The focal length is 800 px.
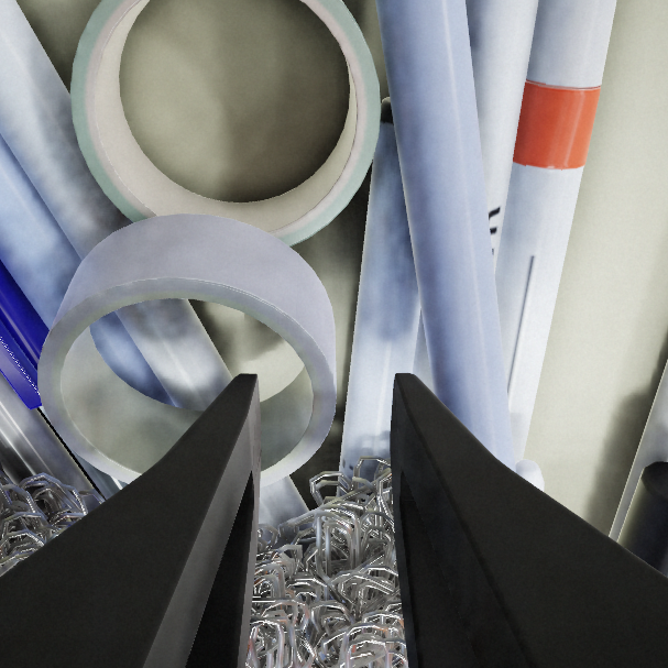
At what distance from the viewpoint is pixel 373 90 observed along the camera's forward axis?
0.362 feet

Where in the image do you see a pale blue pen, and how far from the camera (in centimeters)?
[435, 52], 10.6 centimeters

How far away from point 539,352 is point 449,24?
0.193 ft

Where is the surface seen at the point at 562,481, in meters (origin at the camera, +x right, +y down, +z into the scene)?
(0.047, 0.030, 0.165)

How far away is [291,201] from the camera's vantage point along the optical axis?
0.13 metres

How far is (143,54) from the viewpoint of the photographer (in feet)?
0.41

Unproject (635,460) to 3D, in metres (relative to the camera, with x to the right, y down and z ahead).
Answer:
(0.060, 0.025, 0.159)

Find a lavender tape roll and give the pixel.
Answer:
[142, 256]

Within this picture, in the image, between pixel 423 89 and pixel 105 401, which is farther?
pixel 105 401

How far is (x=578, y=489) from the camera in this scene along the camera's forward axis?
16.6 centimetres

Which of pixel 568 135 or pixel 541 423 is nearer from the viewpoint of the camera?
pixel 568 135

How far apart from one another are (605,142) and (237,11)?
0.208 ft

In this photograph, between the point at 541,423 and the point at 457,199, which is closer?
the point at 457,199

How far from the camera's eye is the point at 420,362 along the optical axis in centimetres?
14.1

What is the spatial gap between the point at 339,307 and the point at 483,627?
0.09 m

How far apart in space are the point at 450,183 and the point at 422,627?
0.193 ft

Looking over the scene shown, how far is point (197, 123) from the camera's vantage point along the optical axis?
129 mm

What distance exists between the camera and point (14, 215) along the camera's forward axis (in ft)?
0.40

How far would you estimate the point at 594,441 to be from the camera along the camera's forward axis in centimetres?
16.1
